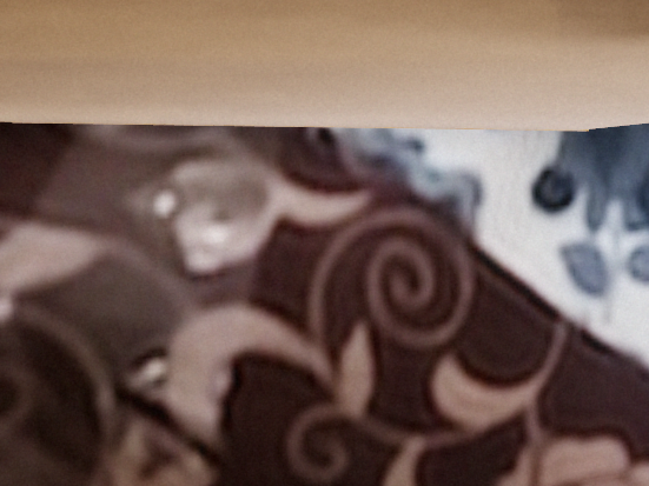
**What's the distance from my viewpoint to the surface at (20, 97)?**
5.0 inches

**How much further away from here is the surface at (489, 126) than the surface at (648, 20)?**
4.1 inches

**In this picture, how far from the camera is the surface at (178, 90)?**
4.7 inches

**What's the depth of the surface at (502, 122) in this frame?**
6.8 inches

